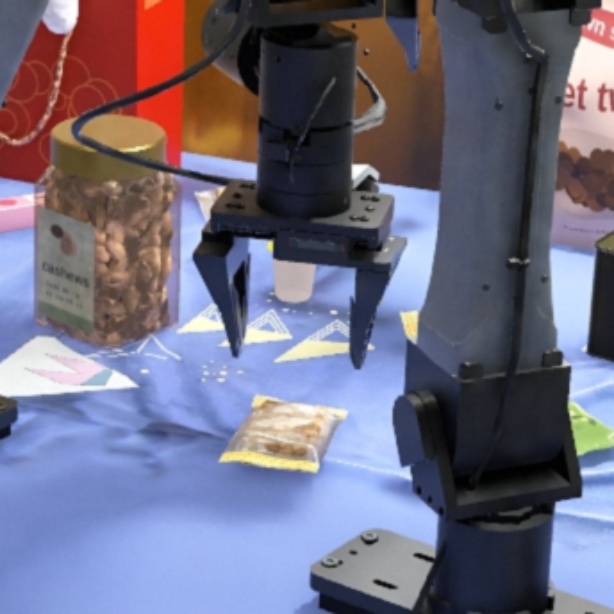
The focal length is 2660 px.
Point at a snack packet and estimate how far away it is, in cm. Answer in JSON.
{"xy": [279, 422], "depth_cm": 164.7}
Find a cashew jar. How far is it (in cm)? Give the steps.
Position in the image: (132, 282)
Opposite edges: (104, 351), (108, 180)
Apparent size = sqrt((108 - 104)^2 + (351 - 180)^2) = 171 px
Actual size ≈ 11.7 cm
Depth = focal length * actual size / apparent size = 2660 * 11.7 / 171 = 182.0 cm
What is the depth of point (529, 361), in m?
1.383
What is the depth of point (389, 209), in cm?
160.1
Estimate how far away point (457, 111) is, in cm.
134.2
